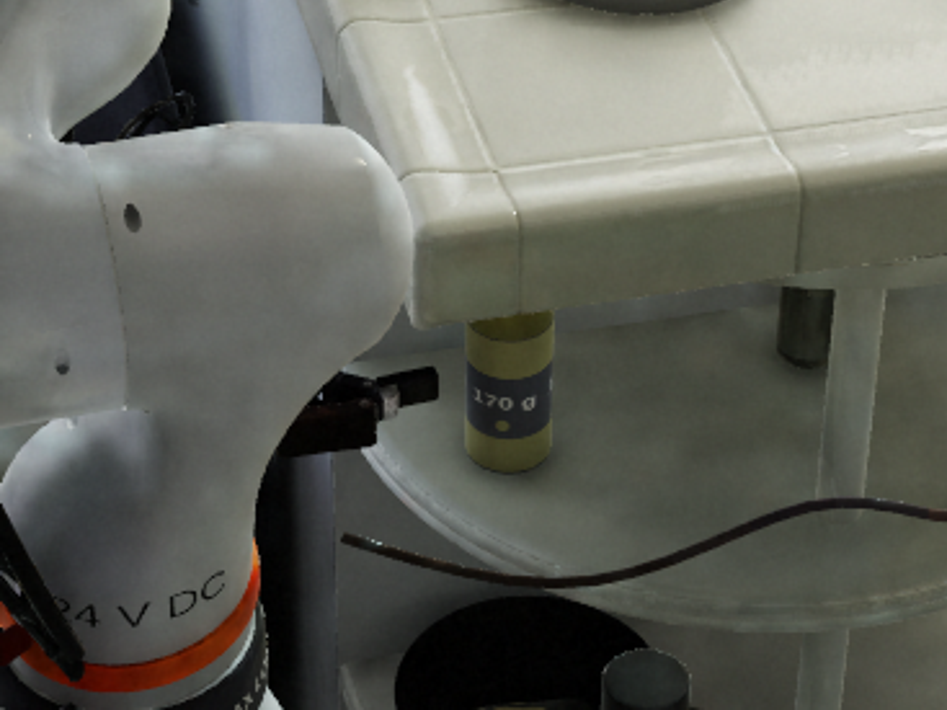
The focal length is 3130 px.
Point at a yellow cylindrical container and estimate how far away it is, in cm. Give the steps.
Location: (517, 380)
Opposite edges: (465, 395), (552, 395)
Span in pixels = 552 − 465 = 87 px
Real span ≈ 5.4 cm
Depth = focal length × real span / span in pixels = 3130 × 5.4 / 87 = 194.3 cm
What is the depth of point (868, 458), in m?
1.984
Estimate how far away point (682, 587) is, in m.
1.878
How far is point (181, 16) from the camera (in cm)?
262.8
